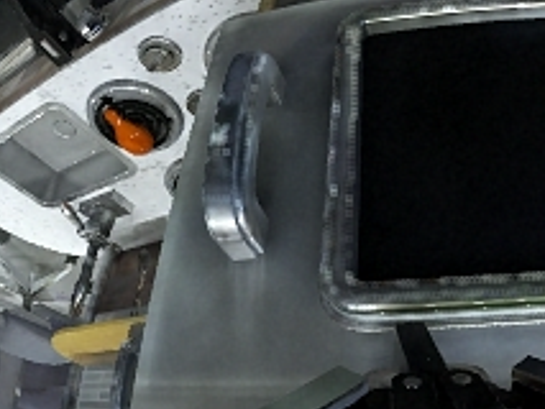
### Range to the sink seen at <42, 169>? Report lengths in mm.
878 millimetres

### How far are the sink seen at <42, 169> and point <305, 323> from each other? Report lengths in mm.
821 millimetres

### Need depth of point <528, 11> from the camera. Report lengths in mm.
232 millimetres

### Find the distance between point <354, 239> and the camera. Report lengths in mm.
190 millimetres

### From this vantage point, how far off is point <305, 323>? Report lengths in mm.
186 millimetres

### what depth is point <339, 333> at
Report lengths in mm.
180 millimetres

